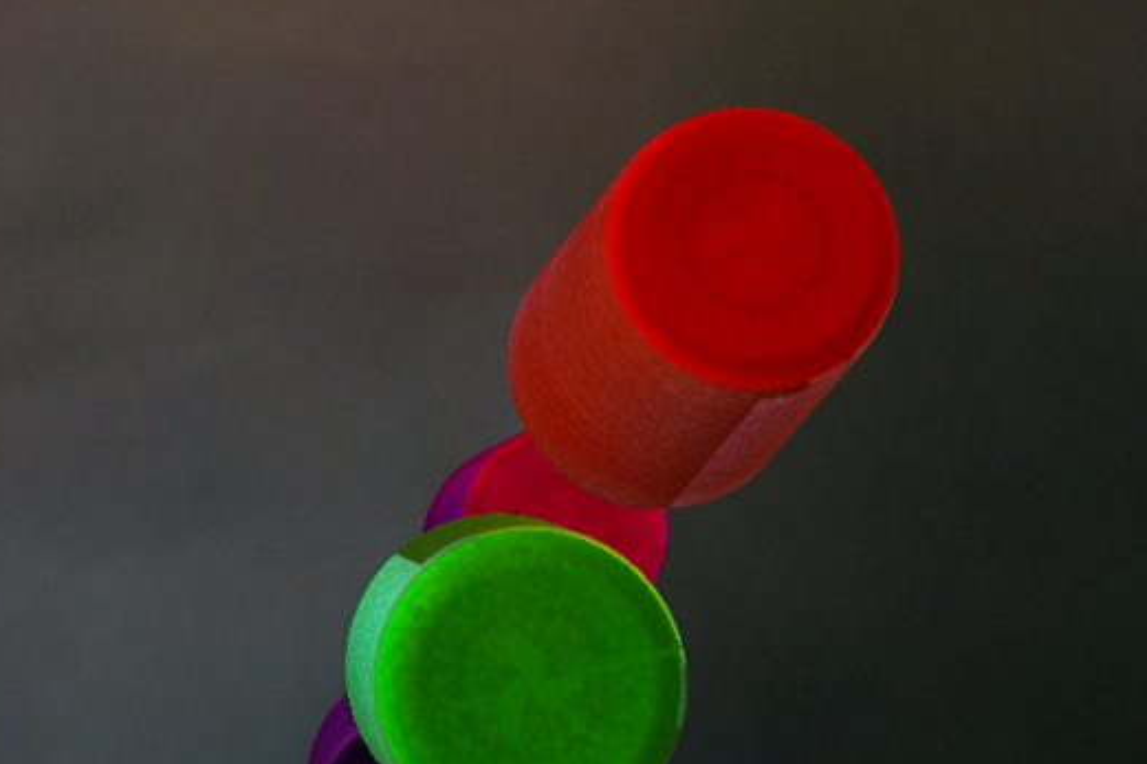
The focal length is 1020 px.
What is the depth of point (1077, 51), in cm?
36.0
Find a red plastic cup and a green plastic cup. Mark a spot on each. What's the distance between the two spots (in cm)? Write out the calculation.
Red plastic cup: at (654, 324), depth: about 17.7 cm
Green plastic cup: at (558, 628), depth: about 17.1 cm
Gap in the image plane: about 5.5 cm
Depth gap = 17.7 - 17.1 = 0.6 cm
Distance = sqrt(gap in the image plane^2 + depth gap^2) = sqrt(5.5^2 + 0.6^2) = 5.5 cm
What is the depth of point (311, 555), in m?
0.34
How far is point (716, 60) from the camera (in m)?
0.36
